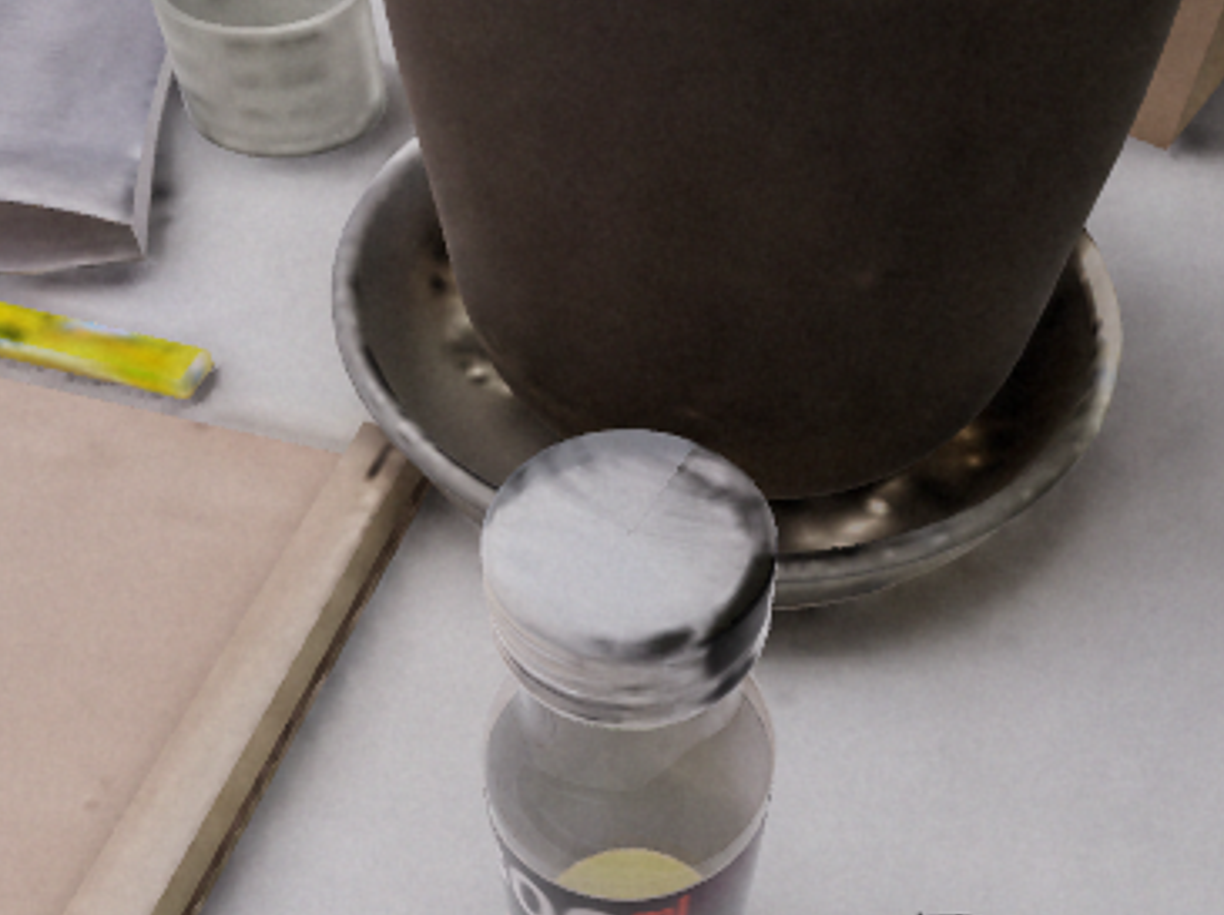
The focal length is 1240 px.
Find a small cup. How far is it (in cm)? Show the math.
Position in the image: (293, 62)
Endpoints: (171, 63), (375, 22)
Span in pixels = √((375 − 171)² + (63 − 22)²) = 208 px
Physical span ≈ 8.3 cm
Depth = focal length × physical span / span in pixels = 1240 × 8.3 / 208 = 49.5 cm
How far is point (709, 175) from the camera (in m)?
0.291
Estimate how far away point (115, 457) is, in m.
0.413
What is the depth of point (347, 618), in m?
0.383
